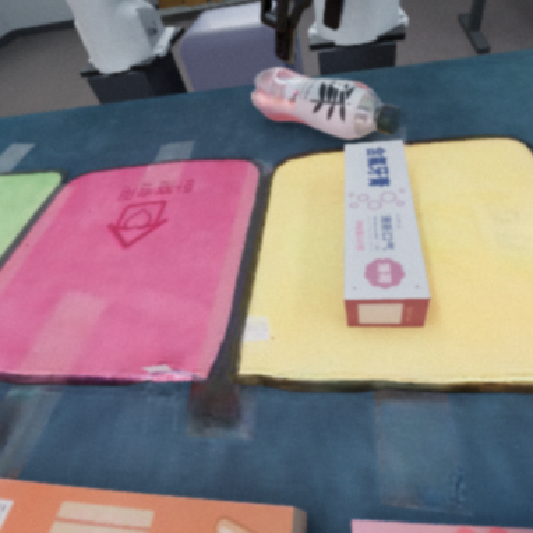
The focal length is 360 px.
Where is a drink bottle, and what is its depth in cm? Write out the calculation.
Location: (278, 95)
Endpoints: (312, 126), (322, 78)
Span in the image = √((322 - 312)² + (126 - 78)²) = 49 px
True span ≈ 5.8 cm
Distance from the camera = focal length · true span / span in the image = 360 · 5.8 / 49 = 42.6 cm
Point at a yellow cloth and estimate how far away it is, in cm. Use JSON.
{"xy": [497, 205], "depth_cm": 34.4}
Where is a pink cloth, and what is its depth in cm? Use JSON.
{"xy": [126, 297], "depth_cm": 34.4}
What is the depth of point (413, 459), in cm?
22.5
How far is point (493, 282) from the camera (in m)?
0.292
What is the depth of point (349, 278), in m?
0.265
